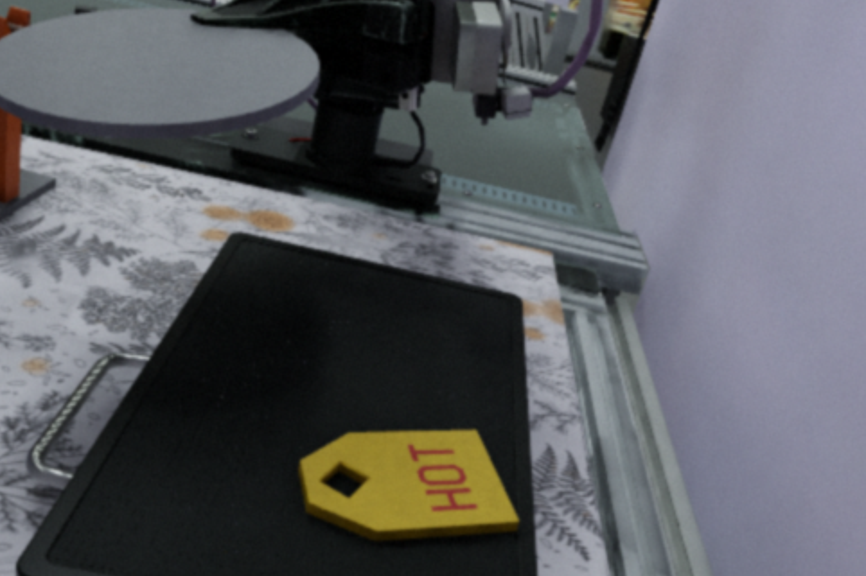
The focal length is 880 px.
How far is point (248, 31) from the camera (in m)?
0.49
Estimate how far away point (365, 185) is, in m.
0.82
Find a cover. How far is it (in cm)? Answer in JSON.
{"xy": [160, 52], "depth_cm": 44.8}
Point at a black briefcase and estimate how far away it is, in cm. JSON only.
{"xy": [211, 494], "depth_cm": 37.0}
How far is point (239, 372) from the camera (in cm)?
44.7
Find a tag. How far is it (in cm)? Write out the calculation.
Pixel: (397, 501)
Edge pixels: (301, 488), (501, 481)
Apparent span = sqrt((501 - 301)^2 + (488 - 481)^2) = 200 px
True span: about 9.3 cm
Depth = focal length * true span / apparent span = 880 * 9.3 / 200 = 40.9 cm
